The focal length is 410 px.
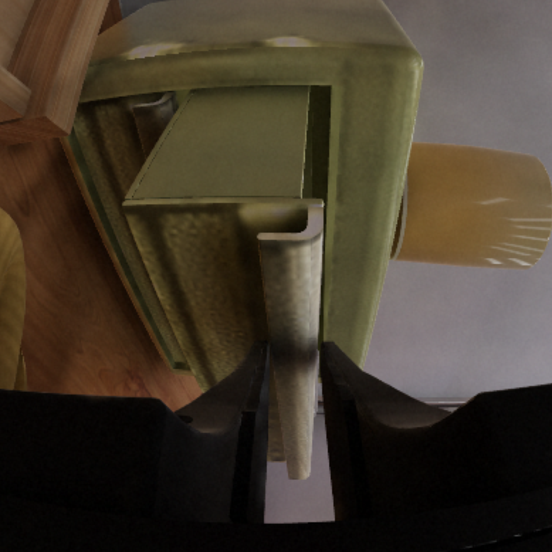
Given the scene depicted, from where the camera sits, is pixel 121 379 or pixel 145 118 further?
pixel 121 379

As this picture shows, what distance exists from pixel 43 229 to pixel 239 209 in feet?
0.42

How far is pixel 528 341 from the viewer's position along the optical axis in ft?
1.79

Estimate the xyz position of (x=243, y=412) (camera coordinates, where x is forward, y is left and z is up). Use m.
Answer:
(0.077, 0.007, -0.027)

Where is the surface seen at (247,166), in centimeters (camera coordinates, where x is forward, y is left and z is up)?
(11.9, 0.9, 3.2)

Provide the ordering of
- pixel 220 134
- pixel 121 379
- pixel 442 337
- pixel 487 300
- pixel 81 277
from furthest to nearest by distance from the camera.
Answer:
pixel 442 337 → pixel 487 300 → pixel 121 379 → pixel 81 277 → pixel 220 134

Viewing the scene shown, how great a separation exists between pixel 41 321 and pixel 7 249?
10.9 cm

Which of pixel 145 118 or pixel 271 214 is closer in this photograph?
pixel 271 214

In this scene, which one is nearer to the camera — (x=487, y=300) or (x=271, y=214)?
(x=271, y=214)

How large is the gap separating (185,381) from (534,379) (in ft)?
1.98

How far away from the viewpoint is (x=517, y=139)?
32.9 centimetres

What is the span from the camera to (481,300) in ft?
1.63

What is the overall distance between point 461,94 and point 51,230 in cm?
32.8

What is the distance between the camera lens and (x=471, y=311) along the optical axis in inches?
20.23

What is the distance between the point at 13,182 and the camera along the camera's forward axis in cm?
15.7

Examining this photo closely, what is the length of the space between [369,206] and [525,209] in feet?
0.31

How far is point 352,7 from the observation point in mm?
194

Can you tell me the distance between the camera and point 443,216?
0.690 ft

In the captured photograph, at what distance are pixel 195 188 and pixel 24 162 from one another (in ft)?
0.36

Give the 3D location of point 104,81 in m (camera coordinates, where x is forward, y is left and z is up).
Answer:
(0.157, 0.076, 0.086)

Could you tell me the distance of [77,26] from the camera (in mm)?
129

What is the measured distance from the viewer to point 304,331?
0.13m

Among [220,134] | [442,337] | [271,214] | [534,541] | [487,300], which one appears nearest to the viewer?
[534,541]
